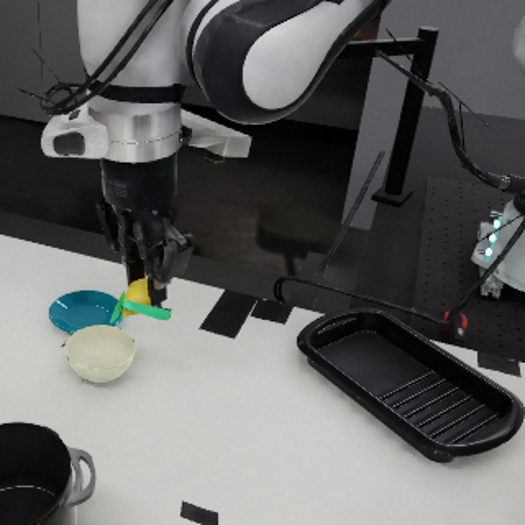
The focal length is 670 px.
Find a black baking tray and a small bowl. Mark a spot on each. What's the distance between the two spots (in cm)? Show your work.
Black baking tray: pixel (417, 409), depth ≈ 75.1 cm
Small bowl: pixel (102, 350), depth ≈ 80.8 cm
Offset across the image ≈ 36.5 cm
Depth offset = 80.8 - 75.1 = 5.7 cm
Total distance = sqrt(offset across the image^2 + depth offset^2) = sqrt(36.5^2 + 5.7^2) = 36.9 cm
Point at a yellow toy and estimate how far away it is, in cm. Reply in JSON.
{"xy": [135, 296], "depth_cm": 72.1}
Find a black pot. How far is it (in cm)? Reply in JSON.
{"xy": [33, 468], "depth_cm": 61.8}
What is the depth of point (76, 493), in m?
0.532
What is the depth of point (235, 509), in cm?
62.7
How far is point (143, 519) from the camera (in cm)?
61.3
